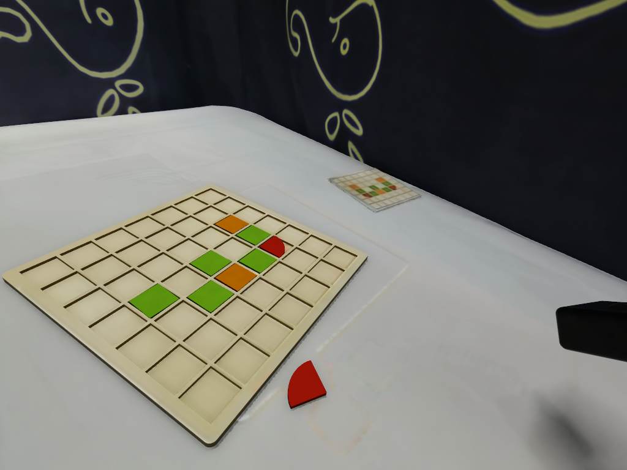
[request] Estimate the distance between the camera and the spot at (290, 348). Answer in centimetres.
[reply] 23.3
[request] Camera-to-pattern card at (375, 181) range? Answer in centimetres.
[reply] 50.2
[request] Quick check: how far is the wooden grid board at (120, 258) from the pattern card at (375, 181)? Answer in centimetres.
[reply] 35.8
